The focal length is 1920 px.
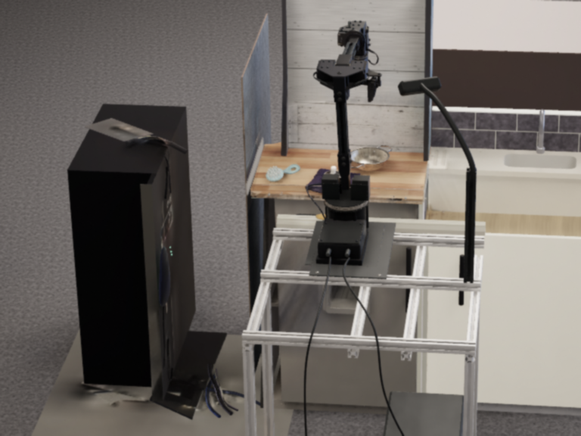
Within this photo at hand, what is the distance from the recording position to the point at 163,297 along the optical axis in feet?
14.967

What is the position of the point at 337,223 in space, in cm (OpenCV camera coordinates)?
(10.0, 1.2, 410.7)

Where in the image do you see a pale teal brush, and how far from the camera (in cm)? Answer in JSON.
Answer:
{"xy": [278, 172], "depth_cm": 442.4}

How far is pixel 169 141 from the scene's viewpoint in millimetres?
4645

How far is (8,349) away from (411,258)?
3.819 feet

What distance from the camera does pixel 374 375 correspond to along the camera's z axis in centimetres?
458.7

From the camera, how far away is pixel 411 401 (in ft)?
13.268

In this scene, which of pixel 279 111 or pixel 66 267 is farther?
pixel 279 111

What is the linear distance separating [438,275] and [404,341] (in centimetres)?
73.7

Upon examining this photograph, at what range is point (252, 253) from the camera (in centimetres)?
463.7

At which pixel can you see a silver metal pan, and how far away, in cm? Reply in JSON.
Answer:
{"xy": [367, 154], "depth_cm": 452.4}

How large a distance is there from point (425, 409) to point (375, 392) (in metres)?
0.599

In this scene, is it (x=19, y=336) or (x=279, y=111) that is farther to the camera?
(x=279, y=111)

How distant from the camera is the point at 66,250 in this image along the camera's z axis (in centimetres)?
545.0

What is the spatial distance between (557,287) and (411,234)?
1.577 ft

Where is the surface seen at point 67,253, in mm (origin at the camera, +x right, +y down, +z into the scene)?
(-630, 100, 5433)

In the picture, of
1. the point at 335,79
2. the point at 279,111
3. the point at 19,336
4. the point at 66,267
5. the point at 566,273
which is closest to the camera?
the point at 335,79

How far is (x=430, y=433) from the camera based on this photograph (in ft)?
12.907

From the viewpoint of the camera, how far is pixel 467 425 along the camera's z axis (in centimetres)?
383.0
